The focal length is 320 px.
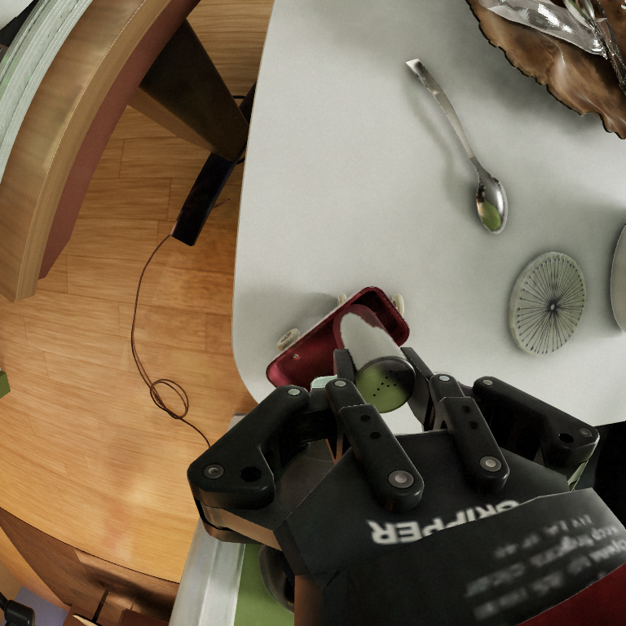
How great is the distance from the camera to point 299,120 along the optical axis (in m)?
0.21

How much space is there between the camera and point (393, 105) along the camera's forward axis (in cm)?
20.8

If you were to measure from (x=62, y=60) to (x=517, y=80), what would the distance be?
16.56 inches

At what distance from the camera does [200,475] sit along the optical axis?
0.07 m

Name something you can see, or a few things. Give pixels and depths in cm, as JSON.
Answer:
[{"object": "metal spoon", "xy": [498, 208], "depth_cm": 21.7}, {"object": "round patterned disc", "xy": [544, 319], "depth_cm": 25.1}]

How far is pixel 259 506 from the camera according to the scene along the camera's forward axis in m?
0.07

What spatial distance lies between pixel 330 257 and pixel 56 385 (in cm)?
149.3

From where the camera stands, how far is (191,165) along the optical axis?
87.8 centimetres

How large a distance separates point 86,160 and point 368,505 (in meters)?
0.37

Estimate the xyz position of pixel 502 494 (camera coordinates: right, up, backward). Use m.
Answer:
(0.049, -0.047, -0.063)

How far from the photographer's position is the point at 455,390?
4.43 inches

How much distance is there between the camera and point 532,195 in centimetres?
22.7

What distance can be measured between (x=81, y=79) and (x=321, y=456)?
639 mm

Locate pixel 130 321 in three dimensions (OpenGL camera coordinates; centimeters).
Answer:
(-65.0, -3.1, -101.6)

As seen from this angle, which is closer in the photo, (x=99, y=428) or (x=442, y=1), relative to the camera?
(x=442, y=1)

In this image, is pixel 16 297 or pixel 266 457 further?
pixel 16 297

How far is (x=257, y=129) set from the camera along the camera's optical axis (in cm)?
21.2

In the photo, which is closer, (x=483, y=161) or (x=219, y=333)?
(x=483, y=161)
